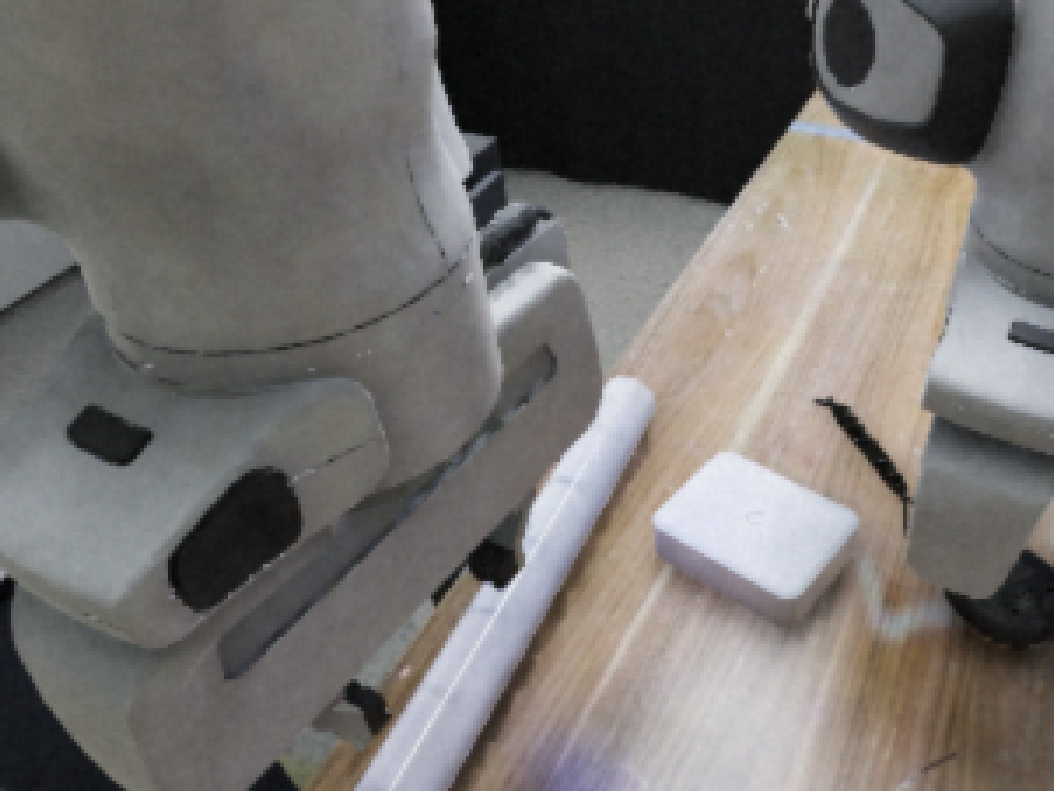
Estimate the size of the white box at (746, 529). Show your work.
True size ≈ 10.1 cm
Endpoints: (679, 490), (832, 579)
Size in the image = √((832 - 679)² + (579 - 490)²) = 177 px
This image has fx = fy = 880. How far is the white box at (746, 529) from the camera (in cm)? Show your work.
Distance = focal length × true size / size in the image = 880 × 10.1 / 177 = 50.2 cm
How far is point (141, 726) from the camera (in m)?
0.194
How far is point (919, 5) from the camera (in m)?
0.295
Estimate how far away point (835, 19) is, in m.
0.333
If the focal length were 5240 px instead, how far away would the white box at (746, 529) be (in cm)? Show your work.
Distance = focal length × true size / size in the image = 5240 × 10.1 / 177 = 299.0 cm
